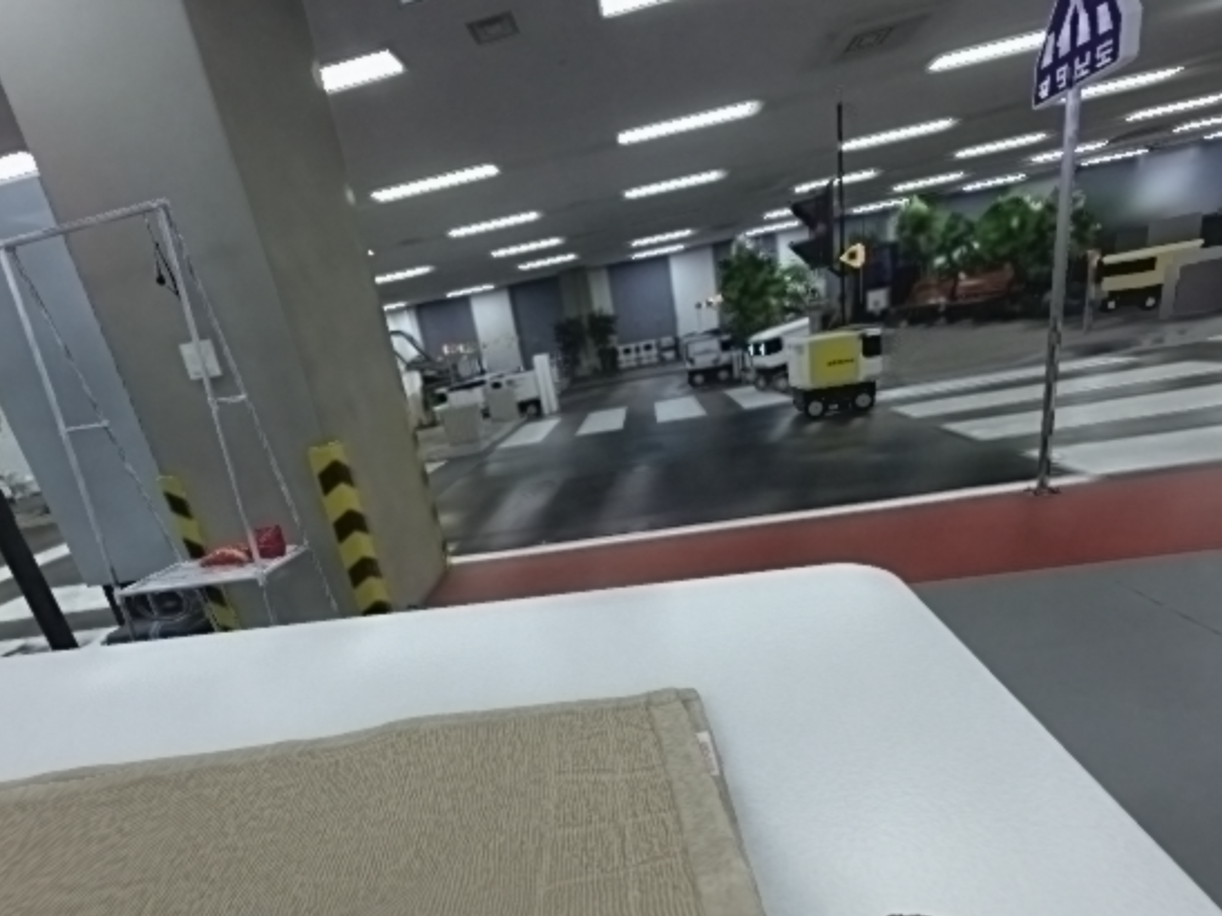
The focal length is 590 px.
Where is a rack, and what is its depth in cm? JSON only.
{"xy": [258, 573], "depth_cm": 184.9}
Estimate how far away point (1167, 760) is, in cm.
116.1
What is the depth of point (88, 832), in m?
0.289
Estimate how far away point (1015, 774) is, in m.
0.238
